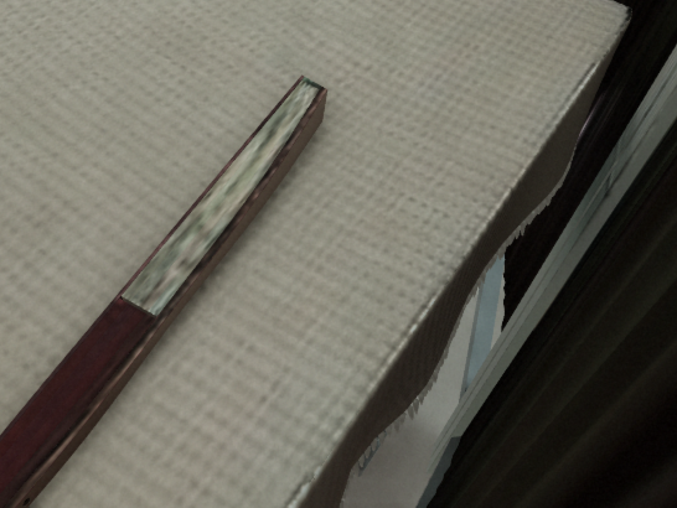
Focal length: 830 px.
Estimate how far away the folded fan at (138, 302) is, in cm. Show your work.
Actual size ≈ 3.3 cm
Edges: (122, 288), (168, 327)
Apparent size = √((168 - 122)² + (327 - 288)²) = 60 px
Depth = focal length · actual size / apparent size = 830 · 3.3 / 60 = 45.6 cm
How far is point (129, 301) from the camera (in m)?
0.45
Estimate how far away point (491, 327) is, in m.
1.15
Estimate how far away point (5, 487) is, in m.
0.39
